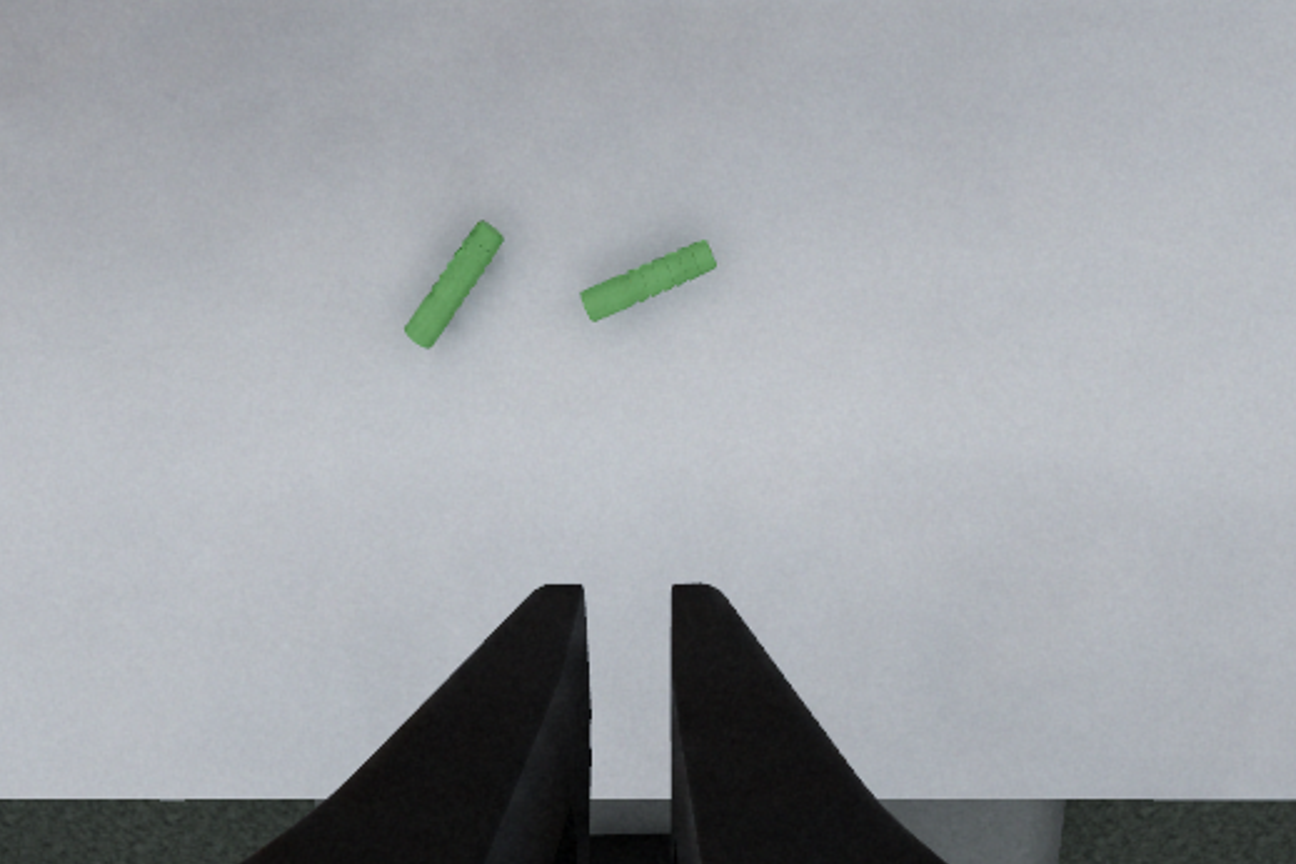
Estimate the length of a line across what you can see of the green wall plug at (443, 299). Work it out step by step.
Physical size ≈ 2.5 cm
Edge pixels: (414, 343), (493, 227)
Size in pixels = √((493 - 414)² + (343 - 227)²) = 140 px
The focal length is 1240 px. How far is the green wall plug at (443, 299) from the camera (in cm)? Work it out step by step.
Distance = focal length × physical size / size in pixels = 1240 × 2.5 / 140 = 22.1 cm
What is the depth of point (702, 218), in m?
0.221
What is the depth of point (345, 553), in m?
0.247
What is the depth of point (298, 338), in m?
0.230
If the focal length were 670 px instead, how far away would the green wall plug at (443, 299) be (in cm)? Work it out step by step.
Distance = focal length × physical size / size in pixels = 670 × 2.5 / 140 = 12.0 cm
